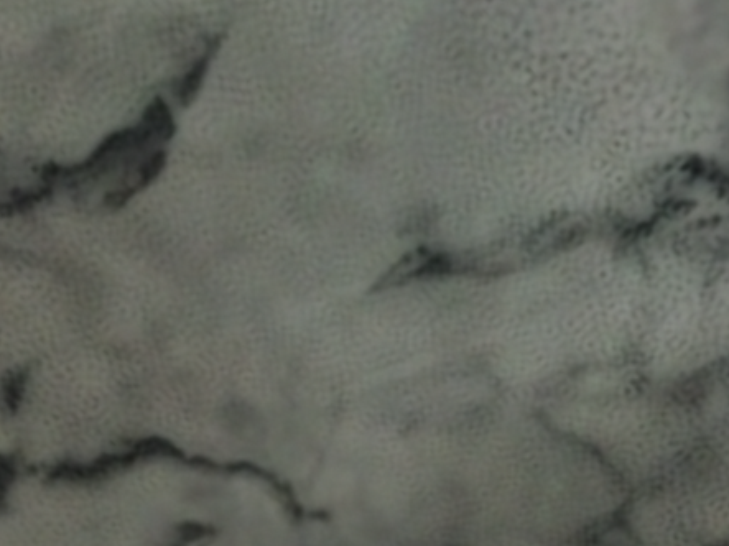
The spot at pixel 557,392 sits 5.2 in from the camera.
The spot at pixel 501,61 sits 4.8 in from the camera.
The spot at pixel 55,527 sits 5.2 in from the camera.
